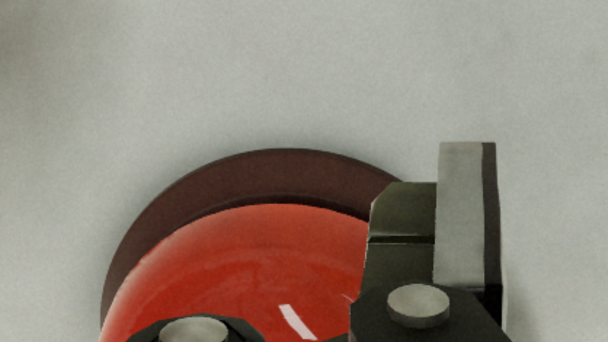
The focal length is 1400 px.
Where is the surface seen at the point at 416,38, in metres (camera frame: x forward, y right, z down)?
(0.234, 0.019, -0.022)

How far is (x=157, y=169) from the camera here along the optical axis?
0.248 m

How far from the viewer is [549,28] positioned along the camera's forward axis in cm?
23.1

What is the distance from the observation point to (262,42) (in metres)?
0.237

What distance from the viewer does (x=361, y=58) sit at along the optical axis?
23.7 cm

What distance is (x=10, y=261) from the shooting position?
10.17 inches

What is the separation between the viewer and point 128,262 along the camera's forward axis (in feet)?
0.810

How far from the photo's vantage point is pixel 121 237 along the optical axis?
0.254m

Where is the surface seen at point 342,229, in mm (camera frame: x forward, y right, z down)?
(227, 6, 9)

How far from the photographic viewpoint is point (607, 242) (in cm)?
24.6

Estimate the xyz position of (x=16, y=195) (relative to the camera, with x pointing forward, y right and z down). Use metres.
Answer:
(0.253, -0.051, 0.004)

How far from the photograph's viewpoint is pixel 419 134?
24.1 cm
